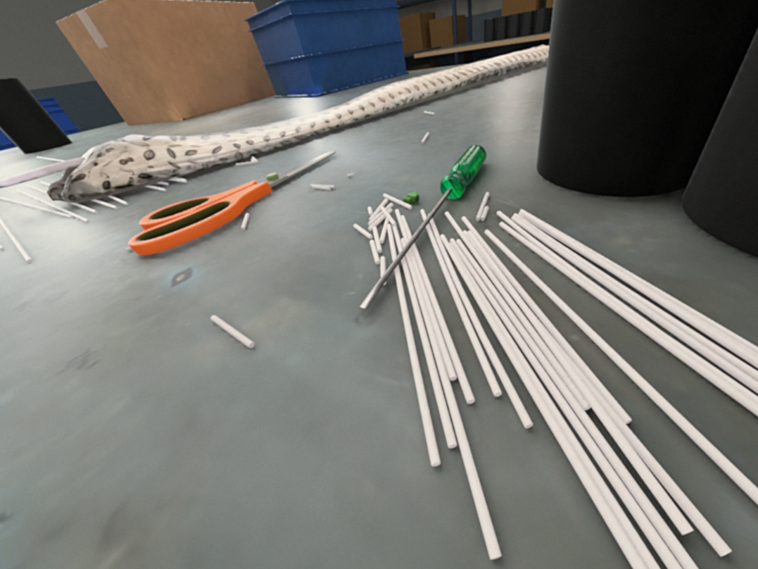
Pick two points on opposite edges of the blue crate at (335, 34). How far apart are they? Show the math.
Physical size ≈ 47.1 cm
Opposite edges: (259, 54), (401, 34)
Size in pixels = √((401 - 259)² + (54 - 34)²) = 143 px
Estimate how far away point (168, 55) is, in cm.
79.7
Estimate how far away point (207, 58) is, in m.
0.886
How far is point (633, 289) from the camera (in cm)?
11.3
